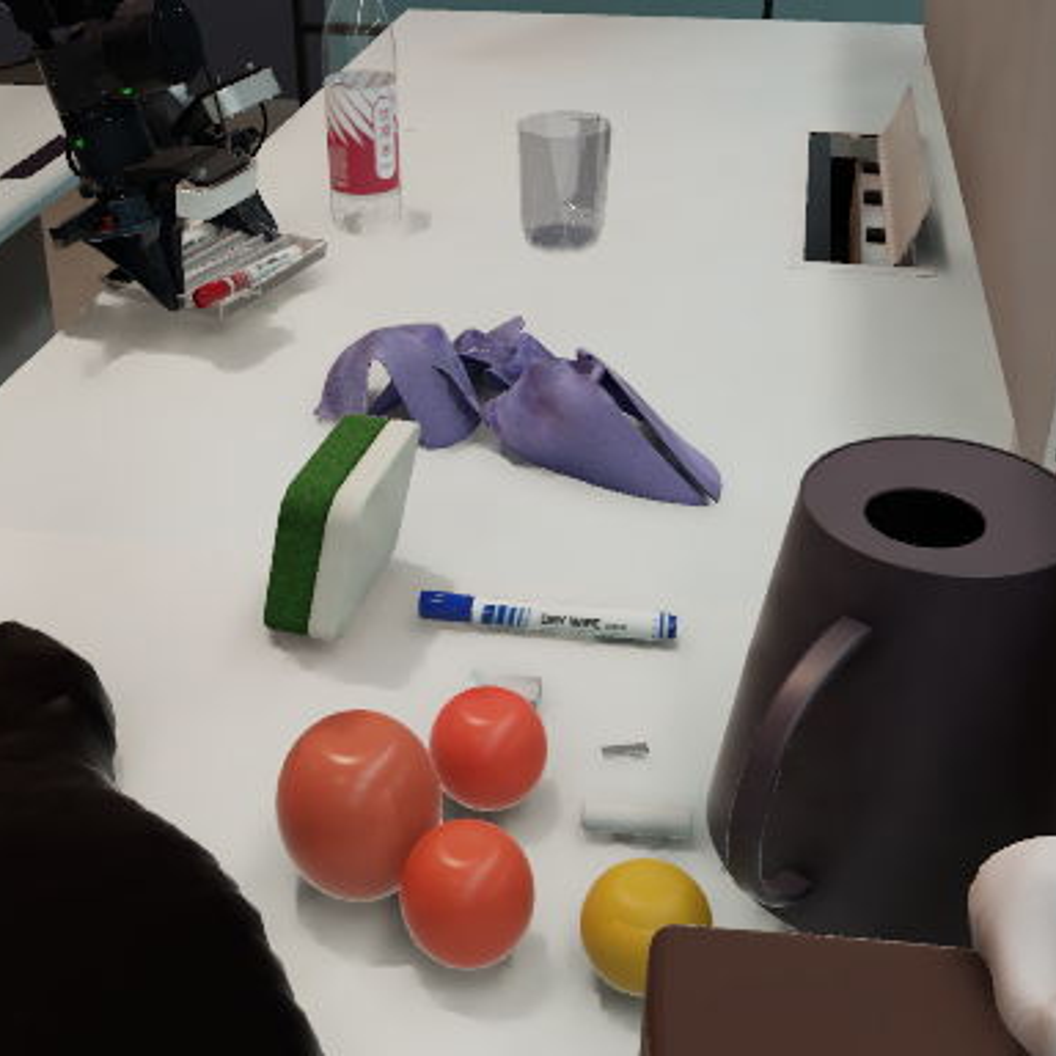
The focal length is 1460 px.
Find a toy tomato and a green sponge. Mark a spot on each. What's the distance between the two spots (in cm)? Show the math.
Toy tomato: pixel (334, 790), depth ≈ 57.6 cm
Green sponge: pixel (303, 592), depth ≈ 75.0 cm
Difference in the image plane ≈ 7.6 cm
Depth difference = 75.0 - 57.6 = 17.4 cm
Straight-line distance = sqrt(difference in the image plane^2 + depth difference^2) = sqrt(7.6^2 + 17.4^2) = 19.0 cm
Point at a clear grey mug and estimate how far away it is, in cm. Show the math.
Location: (554, 147)
Opposite edges: (565, 110), (565, 252)
Span in the image = 252 - 110 = 142 px
True span ≈ 12.4 cm
Distance = focal length * true span / span in the image = 1460 * 12.4 / 142 = 127.5 cm
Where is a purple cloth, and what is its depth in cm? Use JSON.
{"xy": [595, 438], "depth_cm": 89.7}
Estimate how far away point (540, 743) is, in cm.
64.6
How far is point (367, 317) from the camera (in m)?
1.138
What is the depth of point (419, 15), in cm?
202.7
